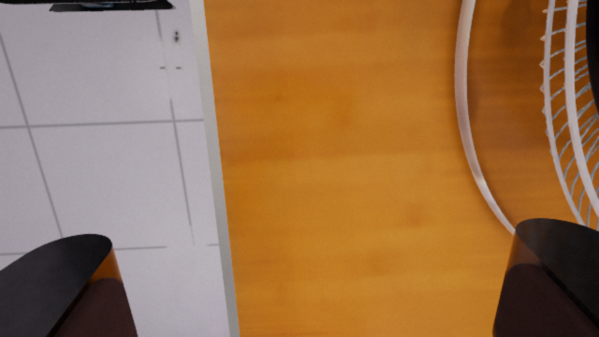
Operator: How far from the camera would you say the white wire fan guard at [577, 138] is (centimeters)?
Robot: 16.0
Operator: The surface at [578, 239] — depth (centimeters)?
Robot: 7.7
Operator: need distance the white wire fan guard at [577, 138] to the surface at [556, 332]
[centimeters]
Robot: 13.8
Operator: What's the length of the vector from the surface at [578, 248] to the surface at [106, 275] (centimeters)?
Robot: 10.7
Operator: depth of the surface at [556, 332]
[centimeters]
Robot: 6.2
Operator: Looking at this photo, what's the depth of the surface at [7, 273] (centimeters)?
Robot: 7.3
